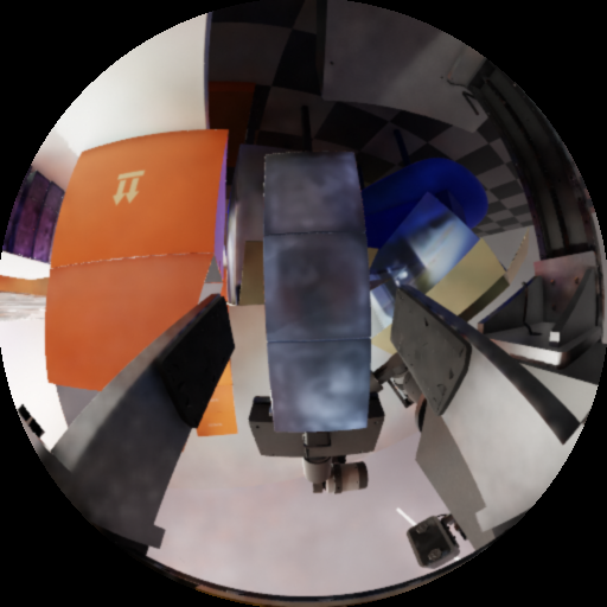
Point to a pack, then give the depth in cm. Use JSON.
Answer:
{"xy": [332, 389], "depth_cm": 8.3}

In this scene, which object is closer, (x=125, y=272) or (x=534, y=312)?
(x=125, y=272)

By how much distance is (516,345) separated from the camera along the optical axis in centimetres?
13.1

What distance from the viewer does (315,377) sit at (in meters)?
0.08

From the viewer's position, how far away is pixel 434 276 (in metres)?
0.68

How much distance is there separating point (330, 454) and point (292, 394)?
0.732ft

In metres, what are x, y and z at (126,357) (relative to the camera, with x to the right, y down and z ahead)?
(-0.158, 0.048, 0.138)

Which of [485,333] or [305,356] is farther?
[485,333]

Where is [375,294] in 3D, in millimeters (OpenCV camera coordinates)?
(331, -41, 934)

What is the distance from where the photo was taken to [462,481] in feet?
0.48

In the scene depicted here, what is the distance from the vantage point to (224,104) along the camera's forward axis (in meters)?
0.55

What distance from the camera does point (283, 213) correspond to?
83mm

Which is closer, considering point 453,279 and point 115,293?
point 115,293

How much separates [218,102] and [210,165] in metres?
0.79

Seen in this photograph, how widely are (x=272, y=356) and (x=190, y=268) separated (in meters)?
0.14

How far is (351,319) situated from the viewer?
83mm

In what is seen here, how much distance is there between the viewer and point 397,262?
32.52 inches

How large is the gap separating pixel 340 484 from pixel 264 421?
8.79 inches
